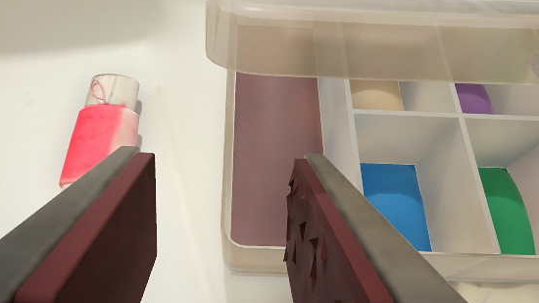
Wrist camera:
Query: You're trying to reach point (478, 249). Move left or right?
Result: right
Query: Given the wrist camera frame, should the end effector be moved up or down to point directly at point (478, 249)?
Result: down
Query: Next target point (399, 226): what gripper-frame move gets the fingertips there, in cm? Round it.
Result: right by 5 / down by 2 / forward by 4
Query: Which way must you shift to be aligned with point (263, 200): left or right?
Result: right
